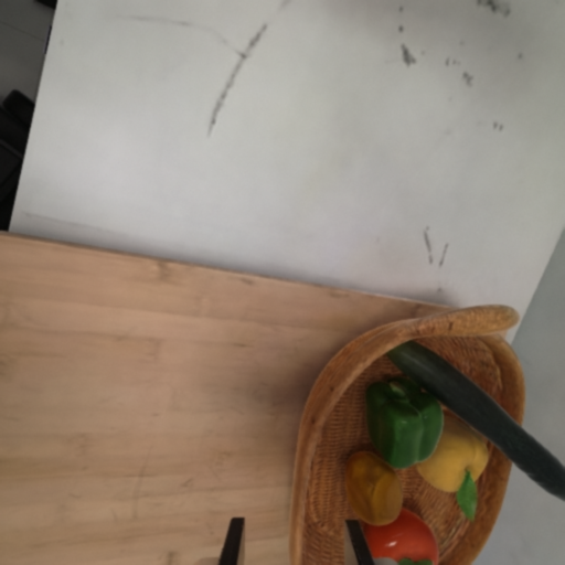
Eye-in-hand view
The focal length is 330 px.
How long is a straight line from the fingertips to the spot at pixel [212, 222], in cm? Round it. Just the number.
24

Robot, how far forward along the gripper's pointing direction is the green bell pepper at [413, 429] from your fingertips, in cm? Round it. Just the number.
15

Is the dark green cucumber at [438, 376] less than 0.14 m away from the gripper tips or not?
No.

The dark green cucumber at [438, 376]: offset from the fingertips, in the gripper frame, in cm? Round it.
right: 15; up: 5; forward: 15

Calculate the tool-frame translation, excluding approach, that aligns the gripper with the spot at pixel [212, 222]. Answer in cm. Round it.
left: 7; up: 20

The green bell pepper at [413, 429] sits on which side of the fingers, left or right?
right

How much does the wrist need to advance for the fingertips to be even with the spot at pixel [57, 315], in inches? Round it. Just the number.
3

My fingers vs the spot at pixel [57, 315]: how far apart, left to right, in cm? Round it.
left: 19

